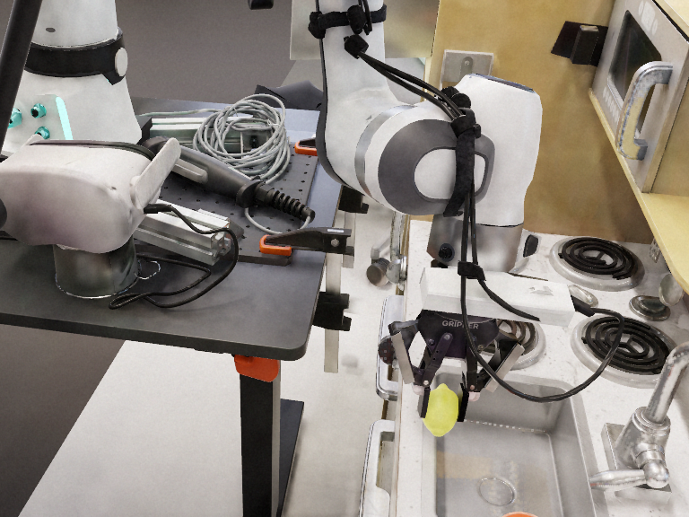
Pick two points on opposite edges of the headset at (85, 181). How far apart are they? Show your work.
True size ≈ 11.4 cm
Opposite edges: (83, 250), (87, 140)
Size in the image = √((87 - 83)² + (250 - 140)²) = 110 px
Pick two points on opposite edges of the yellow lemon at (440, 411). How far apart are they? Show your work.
True size ≈ 5.3 cm
Opposite edges: (434, 435), (448, 388)
Size in the image = √((448 - 434)² + (435 - 388)²) = 49 px
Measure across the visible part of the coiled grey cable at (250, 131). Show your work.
True size ≈ 11.8 cm
Opposite edges: (213, 113), (286, 148)
Size in the image = √((286 - 213)² + (148 - 113)²) = 81 px
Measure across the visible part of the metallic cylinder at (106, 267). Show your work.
True size ≈ 11.1 cm
Opposite edges: (54, 274), (155, 261)
Size in the image = √((155 - 54)² + (274 - 261)²) = 102 px
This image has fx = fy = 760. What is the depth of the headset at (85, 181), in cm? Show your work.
Depth = focal length · true size / size in the image = 760 · 11.4 / 110 = 78.8 cm
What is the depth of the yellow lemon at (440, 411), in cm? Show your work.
Depth = focal length · true size / size in the image = 760 · 5.3 / 49 = 82.2 cm
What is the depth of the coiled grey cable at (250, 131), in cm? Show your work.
Depth = focal length · true size / size in the image = 760 · 11.8 / 81 = 110.7 cm
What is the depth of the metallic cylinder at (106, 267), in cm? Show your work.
Depth = focal length · true size / size in the image = 760 · 11.1 / 102 = 82.7 cm
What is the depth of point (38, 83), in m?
0.918
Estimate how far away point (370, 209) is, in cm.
238.9
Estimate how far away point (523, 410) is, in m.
0.944
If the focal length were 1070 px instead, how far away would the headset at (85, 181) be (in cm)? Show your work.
Depth = focal length · true size / size in the image = 1070 · 11.4 / 110 = 110.9 cm
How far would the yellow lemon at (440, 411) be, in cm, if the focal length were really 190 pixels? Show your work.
Depth = focal length · true size / size in the image = 190 · 5.3 / 49 = 20.6 cm
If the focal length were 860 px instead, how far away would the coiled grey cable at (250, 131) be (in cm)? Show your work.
Depth = focal length · true size / size in the image = 860 · 11.8 / 81 = 125.3 cm
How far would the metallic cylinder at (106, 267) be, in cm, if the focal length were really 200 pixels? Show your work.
Depth = focal length · true size / size in the image = 200 · 11.1 / 102 = 21.8 cm
